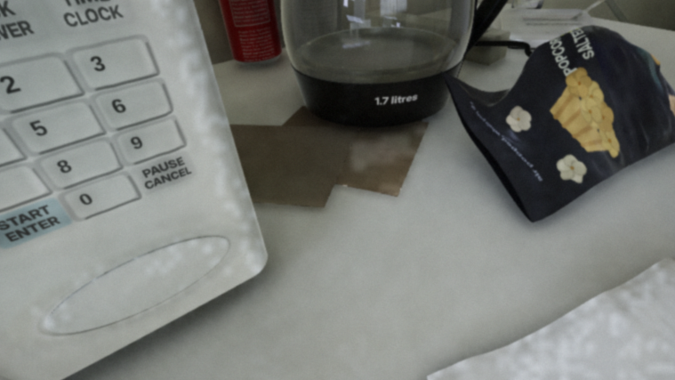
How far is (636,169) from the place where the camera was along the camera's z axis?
9.52 inches

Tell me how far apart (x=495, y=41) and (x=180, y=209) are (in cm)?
37.5

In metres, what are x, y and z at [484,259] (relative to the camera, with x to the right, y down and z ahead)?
(0.079, 0.037, 0.192)

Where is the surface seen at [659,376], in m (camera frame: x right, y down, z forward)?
(0.115, 0.066, 0.127)

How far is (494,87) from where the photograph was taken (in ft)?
1.177

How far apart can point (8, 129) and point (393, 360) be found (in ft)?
0.501

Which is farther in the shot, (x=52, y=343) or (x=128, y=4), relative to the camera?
(x=52, y=343)

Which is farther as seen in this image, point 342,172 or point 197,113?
point 342,172

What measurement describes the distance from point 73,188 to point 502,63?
42.8 centimetres

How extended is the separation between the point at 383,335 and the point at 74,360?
0.124 m

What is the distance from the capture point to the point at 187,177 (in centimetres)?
12.5

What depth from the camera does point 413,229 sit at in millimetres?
213

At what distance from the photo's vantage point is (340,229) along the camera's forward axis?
0.217m

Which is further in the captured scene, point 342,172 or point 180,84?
point 342,172

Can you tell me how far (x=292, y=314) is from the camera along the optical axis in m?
0.174

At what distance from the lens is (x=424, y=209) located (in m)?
0.226

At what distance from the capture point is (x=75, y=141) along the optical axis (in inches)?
3.93
